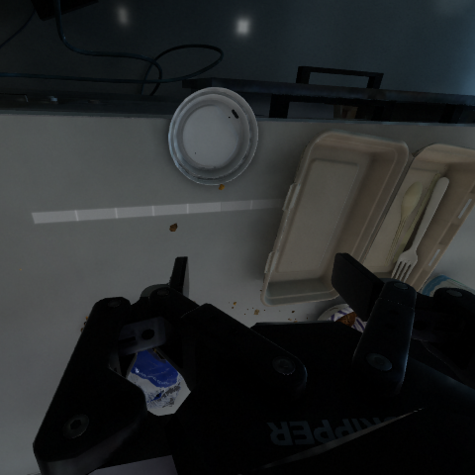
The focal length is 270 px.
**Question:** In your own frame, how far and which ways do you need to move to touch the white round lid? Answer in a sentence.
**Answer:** Along the gripper's own axes, the white round lid is offset from the fingertips by 0.023 meters to the left, 0.064 meters up and 0.149 meters forward.

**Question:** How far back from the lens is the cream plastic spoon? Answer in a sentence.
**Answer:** From where the picture was taken, the cream plastic spoon is about 0.400 meters away.

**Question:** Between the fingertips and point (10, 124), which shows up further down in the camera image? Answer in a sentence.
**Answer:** In the camera image, the fingertips appear further down.

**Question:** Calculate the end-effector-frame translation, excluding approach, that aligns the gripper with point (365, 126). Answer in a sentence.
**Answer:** For a straight-on approach to point (365, 126), shift the end effector 0.164 meters to the right and 0.085 meters up.

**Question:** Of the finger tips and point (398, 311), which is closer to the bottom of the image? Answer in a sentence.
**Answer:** Point (398, 311) is nearer the bottom of the image than the finger tips.

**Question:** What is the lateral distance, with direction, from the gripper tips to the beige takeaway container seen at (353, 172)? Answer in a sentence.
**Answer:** For the fingers to line up with the beige takeaway container seen at (353, 172), the hand should shift 0.153 meters to the right.

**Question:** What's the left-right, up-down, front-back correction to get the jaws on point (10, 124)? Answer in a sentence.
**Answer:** The three-part move needed to put the fingertips on point (10, 124) is 0.201 meters to the left, 0.083 meters up and 0.106 meters forward.

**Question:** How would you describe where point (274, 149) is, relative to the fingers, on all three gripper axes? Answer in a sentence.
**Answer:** Your fingertips get to point (274, 149) if you move the hand 0.048 meters to the right, 0.058 meters up and 0.170 meters forward.

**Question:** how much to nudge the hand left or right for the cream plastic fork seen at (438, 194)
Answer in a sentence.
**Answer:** The lateral shift required before the jaws line up with the cream plastic fork is 0.309 meters to the right.

